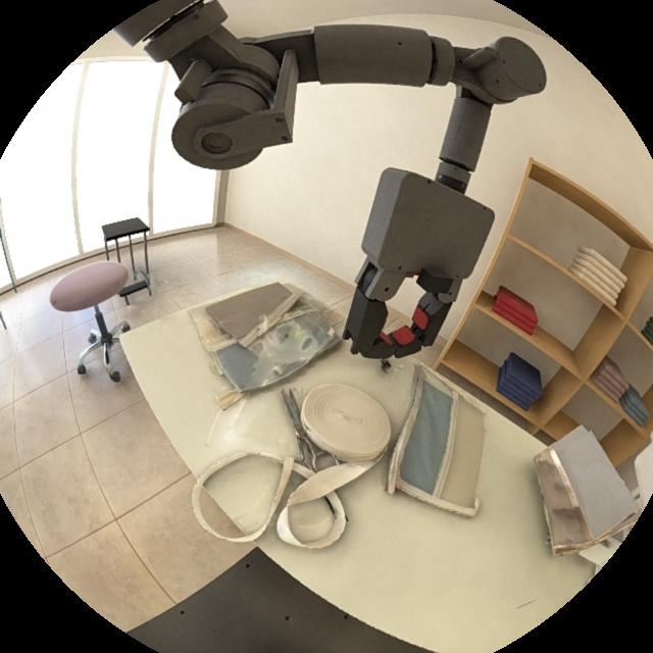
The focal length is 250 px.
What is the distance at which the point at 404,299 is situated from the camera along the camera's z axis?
200.1cm

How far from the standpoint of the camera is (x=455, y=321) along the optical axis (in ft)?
5.85

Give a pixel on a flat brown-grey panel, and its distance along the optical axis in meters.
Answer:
(244, 315), 0.421 meters

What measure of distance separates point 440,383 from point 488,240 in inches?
60.25

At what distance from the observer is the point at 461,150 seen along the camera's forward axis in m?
0.21

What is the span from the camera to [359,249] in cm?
209.2

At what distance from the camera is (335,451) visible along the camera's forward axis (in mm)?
258

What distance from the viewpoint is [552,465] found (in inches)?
8.68

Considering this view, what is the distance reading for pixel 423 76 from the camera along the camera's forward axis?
14.2cm

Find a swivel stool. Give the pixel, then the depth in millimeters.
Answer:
(85,294), 709 millimeters

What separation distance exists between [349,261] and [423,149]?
3.815 feet

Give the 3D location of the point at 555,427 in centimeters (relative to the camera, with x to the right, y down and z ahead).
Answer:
(164.6, 72.2, 118.1)

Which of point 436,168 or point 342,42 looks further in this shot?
point 436,168

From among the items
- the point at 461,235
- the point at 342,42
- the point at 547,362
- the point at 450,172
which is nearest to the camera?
the point at 342,42

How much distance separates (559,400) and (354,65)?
191.3 centimetres

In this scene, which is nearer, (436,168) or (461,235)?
(461,235)

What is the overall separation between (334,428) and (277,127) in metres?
0.29

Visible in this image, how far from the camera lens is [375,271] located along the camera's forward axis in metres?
0.30

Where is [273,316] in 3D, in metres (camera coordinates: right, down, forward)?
(-0.092, -0.017, 0.436)
